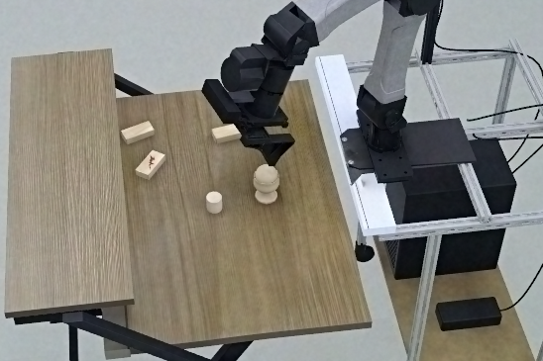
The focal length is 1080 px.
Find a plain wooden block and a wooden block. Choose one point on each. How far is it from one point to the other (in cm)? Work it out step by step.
Plain wooden block: pixel (132, 136), depth ≈ 214.3 cm
Wooden block: pixel (150, 168), depth ≈ 207.8 cm
Difference across the image ≈ 7.3 cm
Depth difference = 214.3 - 207.8 = 6.5 cm
Distance = sqrt(difference across the image^2 + depth difference^2) = sqrt(7.3^2 + 6.5^2) = 9.8 cm
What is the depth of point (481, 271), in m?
2.590
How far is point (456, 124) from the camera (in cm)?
217.4
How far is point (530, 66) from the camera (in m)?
2.302
